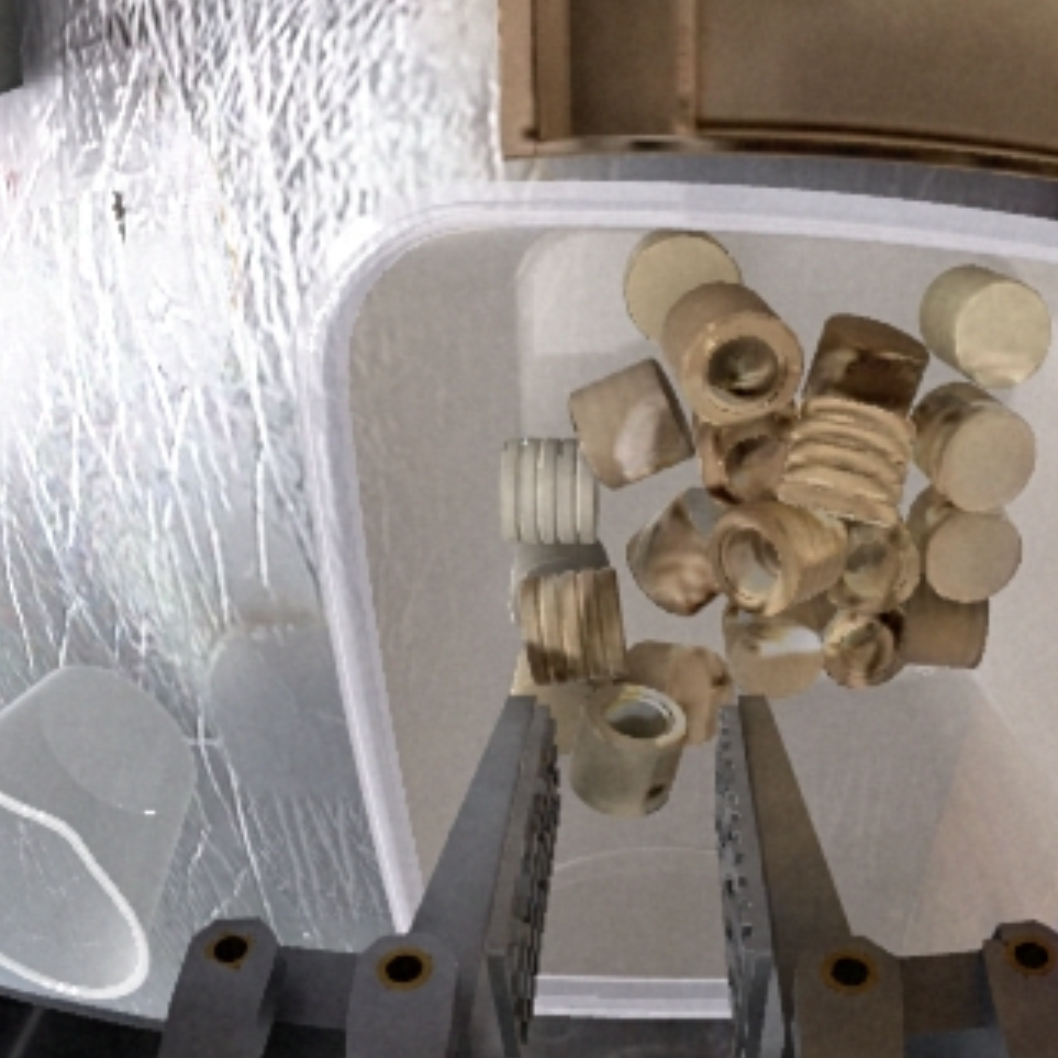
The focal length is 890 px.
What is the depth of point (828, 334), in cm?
14.2
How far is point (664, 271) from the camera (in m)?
0.133
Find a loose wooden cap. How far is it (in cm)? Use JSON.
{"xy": [608, 756], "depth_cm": 14.6}
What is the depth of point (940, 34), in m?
0.129
